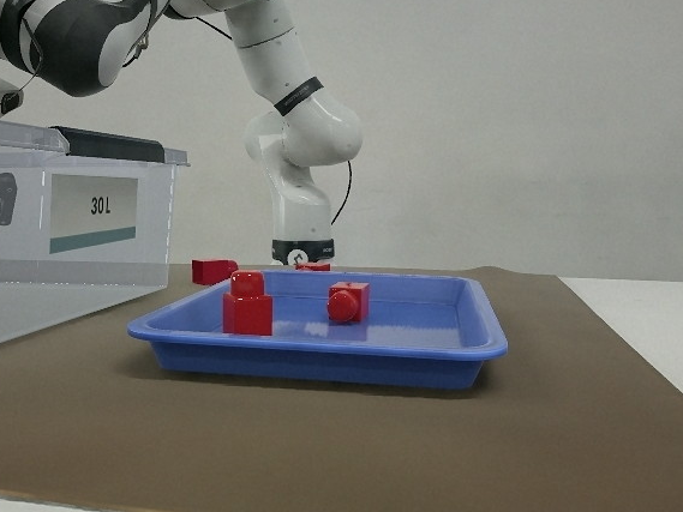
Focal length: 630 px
Looking at this photo, is the spot at column 621, row 178 farther from the camera than the blue tray at column 397, row 338?
1) Yes
2) No
1)
please estimate depth for the red block at column 346, row 301
1) 400 mm
2) 574 mm
2)
I'm wondering how far the red block at column 346, row 301 is from the blue tray at column 397, row 338.
1) 64 mm
2) 104 mm
1)
How far into the scene is the spot at column 187, row 40, counting from the camera?
1) 1121 mm
2) 1697 mm
2)
Which lies at the greater depth: the spot at column 167, row 492 or the spot at column 93, row 31?
1) the spot at column 93, row 31
2) the spot at column 167, row 492
1)
Please report the distance between the lens and the spot at column 475, row 293.
1) 606 mm
2) 373 mm
1)
Tell me how far into the scene the spot at column 132, row 143 sits, measured from the camera.
1) 187 mm
2) 622 mm
3) 341 mm
2)
